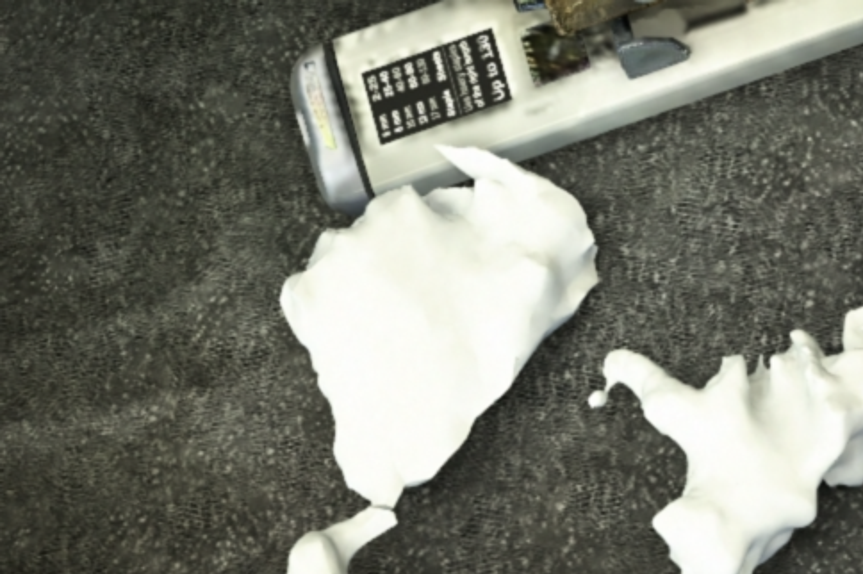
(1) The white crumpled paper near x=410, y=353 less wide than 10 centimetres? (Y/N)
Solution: N
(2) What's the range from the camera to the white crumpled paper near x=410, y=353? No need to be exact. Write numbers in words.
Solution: One hundred ninety-three centimetres
